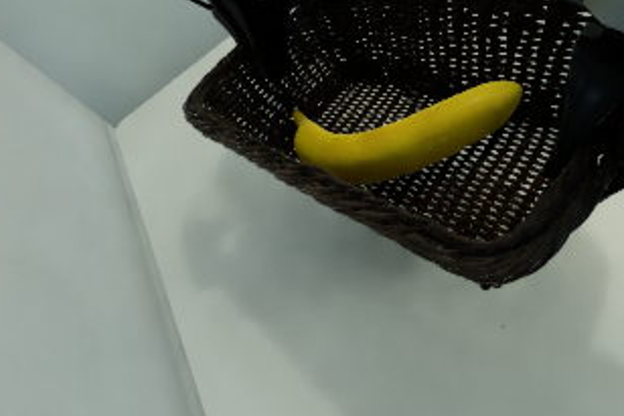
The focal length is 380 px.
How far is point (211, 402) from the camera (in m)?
0.331
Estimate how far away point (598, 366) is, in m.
0.246
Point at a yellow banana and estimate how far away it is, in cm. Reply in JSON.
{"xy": [464, 118], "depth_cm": 25.6}
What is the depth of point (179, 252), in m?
0.452
